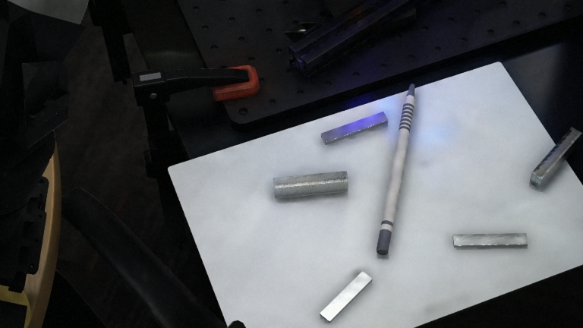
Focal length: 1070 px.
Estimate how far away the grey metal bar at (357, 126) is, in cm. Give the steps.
True size: about 5.7 cm
Endpoints: (322, 139), (386, 116)
Apparent size = sqrt((386 - 322)^2 + (139 - 116)^2) = 68 px
Depth = focal length * true size / apparent size = 1070 * 5.7 / 68 = 89.7 cm
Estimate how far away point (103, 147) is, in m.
1.821
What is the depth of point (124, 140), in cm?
182.8
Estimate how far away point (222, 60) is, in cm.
92.0
